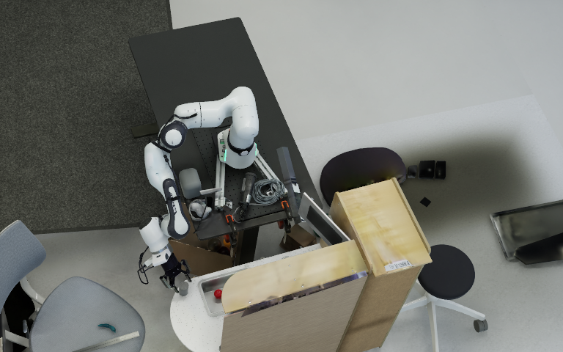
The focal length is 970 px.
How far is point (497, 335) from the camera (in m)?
5.02
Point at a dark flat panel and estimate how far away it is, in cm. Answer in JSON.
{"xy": [522, 254], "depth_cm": 525.5}
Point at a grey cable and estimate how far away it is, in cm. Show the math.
Location: (274, 197)
Endpoints: (266, 178), (266, 205)
Size in pixels = 205 - 178 = 27 px
Real size ≈ 12.3 cm
Distance from the camera = focal length × real size / size in pixels = 970 × 12.3 / 27 = 441.9 cm
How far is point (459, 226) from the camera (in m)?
5.35
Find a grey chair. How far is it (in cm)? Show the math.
Location: (54, 323)
Endpoints: (28, 347), (81, 277)
Size in pixels = √((81 - 28)² + (347 - 277)²) = 88 px
Real size ≈ 39.3 cm
Distance from the camera = focal length × real size / size in pixels = 970 × 39.3 / 88 = 433.2 cm
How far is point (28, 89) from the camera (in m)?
5.50
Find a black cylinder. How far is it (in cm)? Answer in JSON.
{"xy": [248, 182], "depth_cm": 444.3}
